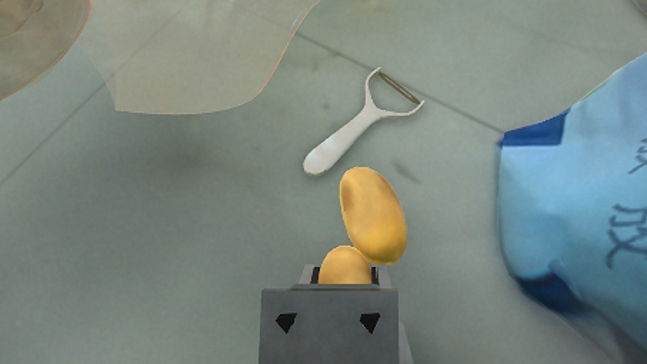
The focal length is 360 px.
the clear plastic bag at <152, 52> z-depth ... 347 millimetres.
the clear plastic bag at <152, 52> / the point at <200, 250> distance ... 193 millimetres.
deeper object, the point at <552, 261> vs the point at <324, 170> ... The point at <324, 170>.
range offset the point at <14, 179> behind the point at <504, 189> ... 51 millimetres.
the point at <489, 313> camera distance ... 256 millimetres.
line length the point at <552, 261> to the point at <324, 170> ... 172 millimetres.
